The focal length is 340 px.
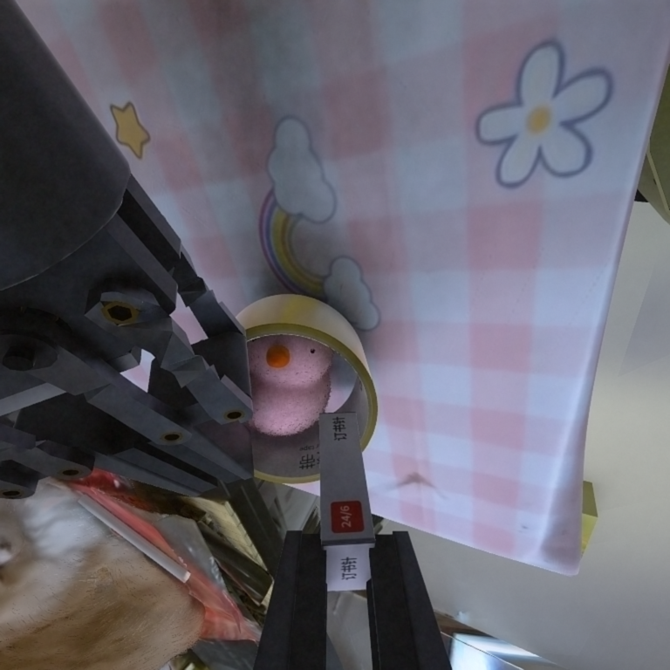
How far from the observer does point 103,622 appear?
0.416 metres

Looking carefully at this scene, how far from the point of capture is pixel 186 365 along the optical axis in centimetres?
8.2

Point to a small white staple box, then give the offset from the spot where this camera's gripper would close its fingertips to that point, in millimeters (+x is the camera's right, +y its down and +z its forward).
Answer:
(348, 499), offset (1, -18, 4)

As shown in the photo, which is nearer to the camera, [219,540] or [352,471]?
[352,471]

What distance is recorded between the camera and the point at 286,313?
0.151 metres

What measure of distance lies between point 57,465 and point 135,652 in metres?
0.500

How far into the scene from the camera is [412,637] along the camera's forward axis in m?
0.078

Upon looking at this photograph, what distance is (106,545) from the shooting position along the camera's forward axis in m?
0.414

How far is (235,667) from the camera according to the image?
758 mm

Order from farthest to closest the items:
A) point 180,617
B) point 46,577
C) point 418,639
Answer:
point 180,617 → point 46,577 → point 418,639

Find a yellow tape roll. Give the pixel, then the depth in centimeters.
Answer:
[318,324], 14.9 centimeters

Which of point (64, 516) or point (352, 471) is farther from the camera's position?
point (64, 516)

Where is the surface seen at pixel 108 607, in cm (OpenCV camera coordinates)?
(-27.9, 33.6, 42.3)

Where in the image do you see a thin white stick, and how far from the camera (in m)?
(161,560), 0.409 m

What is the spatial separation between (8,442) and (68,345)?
0.041m

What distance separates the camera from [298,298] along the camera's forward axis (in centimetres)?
17.4

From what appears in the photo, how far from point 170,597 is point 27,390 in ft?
1.635

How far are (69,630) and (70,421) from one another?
1.620ft

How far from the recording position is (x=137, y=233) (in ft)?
0.247

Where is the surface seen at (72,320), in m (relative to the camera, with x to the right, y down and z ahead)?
(-0.052, -0.003, 0.068)
